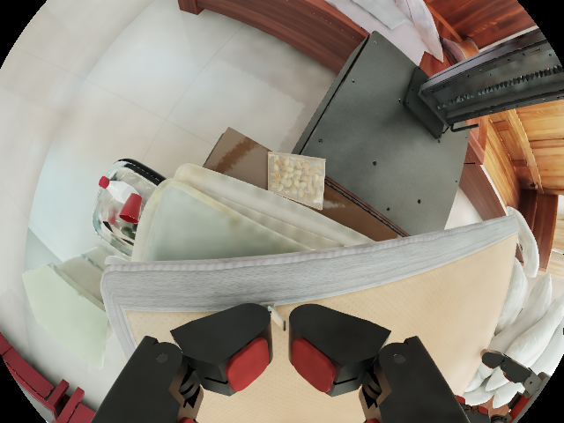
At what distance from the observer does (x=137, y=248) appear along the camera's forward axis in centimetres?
23.5

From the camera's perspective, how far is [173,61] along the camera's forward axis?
721 mm

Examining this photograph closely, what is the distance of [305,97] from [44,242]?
4.922 feet

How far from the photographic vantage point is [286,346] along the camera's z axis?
0.15 metres

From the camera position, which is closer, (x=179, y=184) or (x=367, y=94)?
(x=179, y=184)

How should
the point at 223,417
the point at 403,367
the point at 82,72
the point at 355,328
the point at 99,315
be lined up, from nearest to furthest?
1. the point at 403,367
2. the point at 355,328
3. the point at 223,417
4. the point at 99,315
5. the point at 82,72

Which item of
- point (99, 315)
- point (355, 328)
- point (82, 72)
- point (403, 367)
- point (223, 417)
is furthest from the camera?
point (82, 72)

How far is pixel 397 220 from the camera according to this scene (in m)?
0.51

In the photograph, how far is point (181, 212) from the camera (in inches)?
7.58

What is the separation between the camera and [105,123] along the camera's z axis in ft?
2.24

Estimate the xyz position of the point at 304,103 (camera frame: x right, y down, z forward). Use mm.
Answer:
(97, -465, 857)

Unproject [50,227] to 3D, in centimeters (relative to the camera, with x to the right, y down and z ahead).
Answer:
(-115.2, 8.1, 64.0)

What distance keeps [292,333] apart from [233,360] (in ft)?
0.12

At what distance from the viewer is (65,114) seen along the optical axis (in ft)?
2.01

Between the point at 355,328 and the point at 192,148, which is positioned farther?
the point at 192,148

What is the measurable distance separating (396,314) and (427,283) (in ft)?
0.16

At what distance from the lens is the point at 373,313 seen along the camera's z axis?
16.9 cm

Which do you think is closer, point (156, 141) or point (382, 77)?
point (382, 77)

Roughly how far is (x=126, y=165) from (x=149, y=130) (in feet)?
1.12

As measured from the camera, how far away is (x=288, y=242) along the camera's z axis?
223 mm

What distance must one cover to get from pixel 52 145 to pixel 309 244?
4.198 ft

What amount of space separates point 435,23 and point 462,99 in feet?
2.55

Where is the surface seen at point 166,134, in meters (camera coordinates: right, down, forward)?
(-0.465, -0.310, 0.752)
